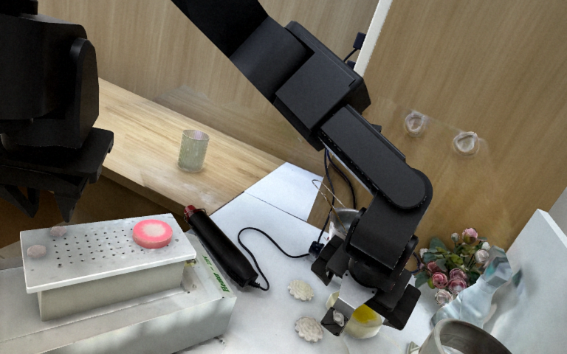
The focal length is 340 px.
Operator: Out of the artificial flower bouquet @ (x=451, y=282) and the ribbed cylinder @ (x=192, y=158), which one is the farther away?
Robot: The ribbed cylinder.
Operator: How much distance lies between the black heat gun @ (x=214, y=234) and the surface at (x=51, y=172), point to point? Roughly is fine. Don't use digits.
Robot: Fourteen inches.
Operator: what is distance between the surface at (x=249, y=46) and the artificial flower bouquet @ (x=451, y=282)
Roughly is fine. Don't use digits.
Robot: Twenty-one inches.
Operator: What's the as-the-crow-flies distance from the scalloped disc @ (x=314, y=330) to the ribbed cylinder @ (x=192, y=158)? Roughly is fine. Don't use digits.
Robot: Twenty-one inches.
